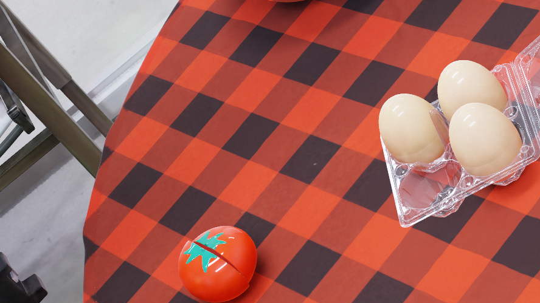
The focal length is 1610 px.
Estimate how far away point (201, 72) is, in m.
1.395
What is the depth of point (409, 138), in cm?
111.0
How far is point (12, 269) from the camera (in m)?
1.274
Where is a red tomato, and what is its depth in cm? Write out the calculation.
Pixel: (211, 271)
Endpoints: (178, 260), (238, 295)
Span in pixels = √((238 - 178)² + (295 - 260)²) = 69 px
True span ≈ 5.1 cm
Depth = focal length · true span / span in pixels = 1610 · 5.1 / 69 = 119.0 cm
